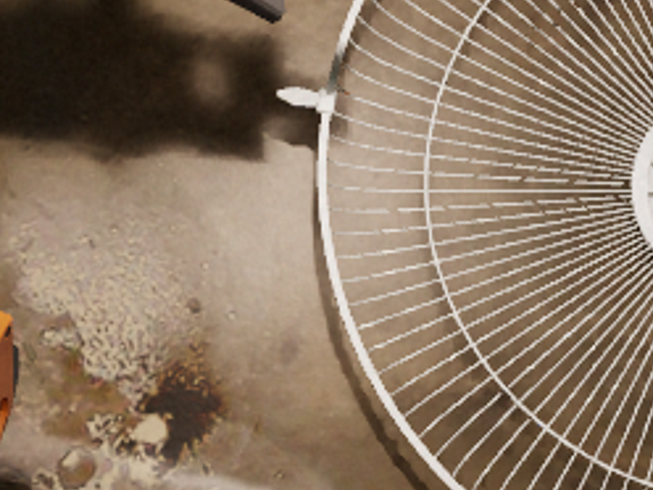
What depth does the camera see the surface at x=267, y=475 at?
33.3 in.

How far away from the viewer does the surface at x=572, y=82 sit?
34.1 in.

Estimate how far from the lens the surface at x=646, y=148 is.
33.5 in.

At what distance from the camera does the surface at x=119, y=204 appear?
33.7 in.

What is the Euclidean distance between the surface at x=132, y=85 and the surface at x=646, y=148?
10.6 in.

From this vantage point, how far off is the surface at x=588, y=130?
34.0 in.

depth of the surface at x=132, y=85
34.0 in.

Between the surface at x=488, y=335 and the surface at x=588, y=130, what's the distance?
4.9 in.

